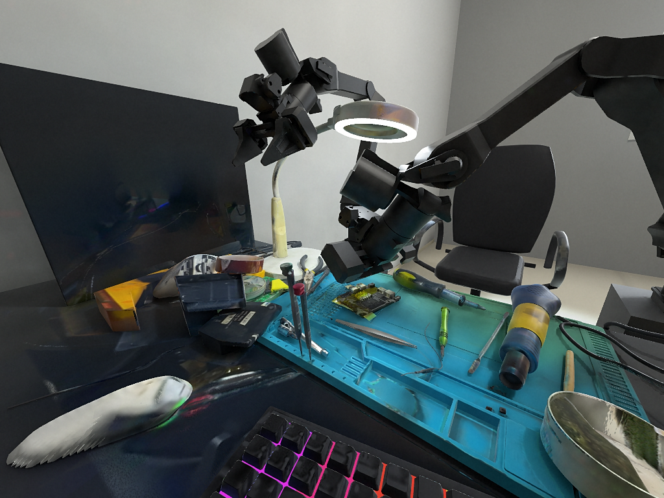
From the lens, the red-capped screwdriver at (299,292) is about 9.8 in away.
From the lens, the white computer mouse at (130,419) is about 8.6 in away.
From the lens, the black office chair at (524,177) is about 48.9 in away.
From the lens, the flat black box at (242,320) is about 13.5 in away.
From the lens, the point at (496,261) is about 48.0 in away.
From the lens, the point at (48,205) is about 15.8 in away.
